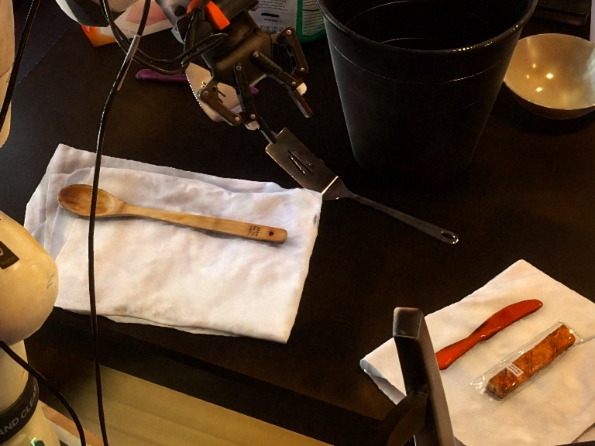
Prompt: Tell me: the metal turner seen at (x=286, y=138) or the brown snack bar seen at (x=501, y=390), which is nearer the camera?
[A] the brown snack bar
[B] the metal turner
Response: [A] the brown snack bar

Prompt: Distance, the metal turner seen at (x=286, y=138) to the black chair seen at (x=421, y=376)?
[A] 0.6m
[B] 1.3m
Response: [A] 0.6m

Prompt: How far does the black chair seen at (x=421, y=376) lie from the point of view of this shot?
[A] 0.4m
[B] 0.2m
[C] 1.3m
[D] 0.7m
Response: [C] 1.3m

Prompt: So how far away from us is the wooden spoon seen at (x=122, y=207) in this picture?
[A] 1.8m
[B] 7.6m
[C] 3.7m
[D] 0.8m
Response: [A] 1.8m

Prompt: the depth at the point at (x=167, y=235)?
[A] 0.5m
[B] 1.7m
[C] 0.9m
[D] 3.3m
Response: [B] 1.7m

Prompt: Checking: how far is the point at (x=125, y=139) from my camera right now?
[A] 3.1m
[B] 1.9m
Response: [B] 1.9m

Prompt: How far is the brown snack bar seen at (x=501, y=390) located from the point at (x=458, y=88)?
[A] 0.4m
[B] 0.1m
[C] 0.2m
Response: [A] 0.4m

Prompt: Estimate depth: the point at (x=296, y=52).
[A] 0.8m
[B] 3.5m
[C] 1.6m
[D] 7.4m
Response: [C] 1.6m

